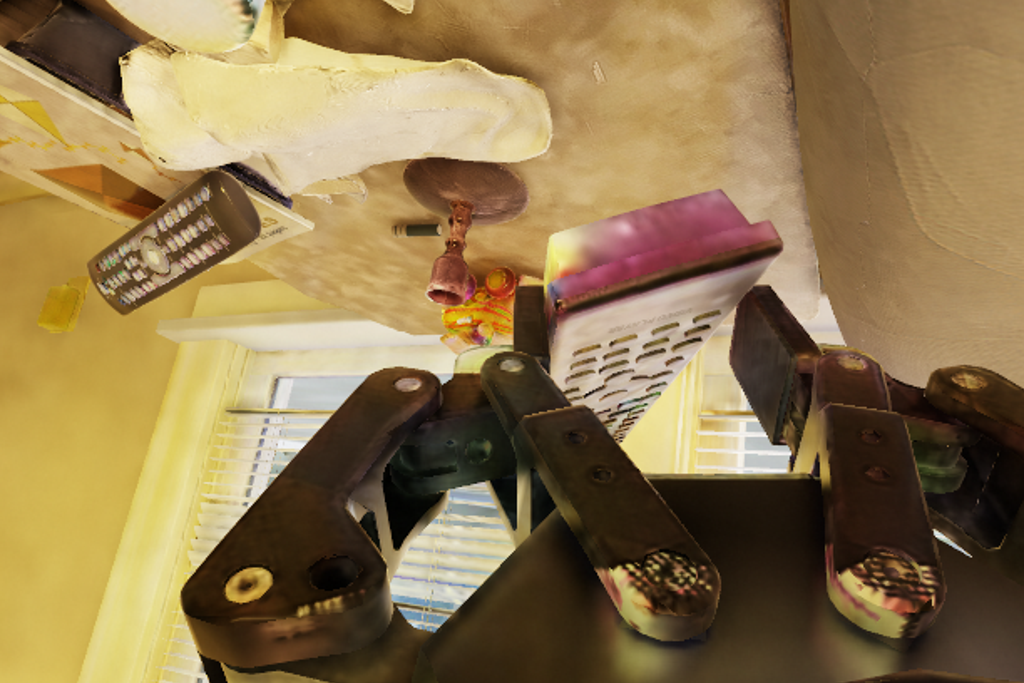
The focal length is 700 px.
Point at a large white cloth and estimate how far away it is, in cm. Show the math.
Pixel: (429, 104)
Opposite edges: (125, 54), (546, 149)
Apparent size = sqrt((546 - 125)**2 + (149 - 54)**2) = 432 px
Real size ~ 23.3 cm
Distance = focal length * real size / apparent size = 700 * 23.3 / 432 = 37.8 cm
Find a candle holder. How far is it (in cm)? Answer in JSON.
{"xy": [469, 198], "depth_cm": 50.8}
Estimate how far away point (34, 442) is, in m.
1.287
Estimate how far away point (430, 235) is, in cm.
58.4
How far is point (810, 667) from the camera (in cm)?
7.6
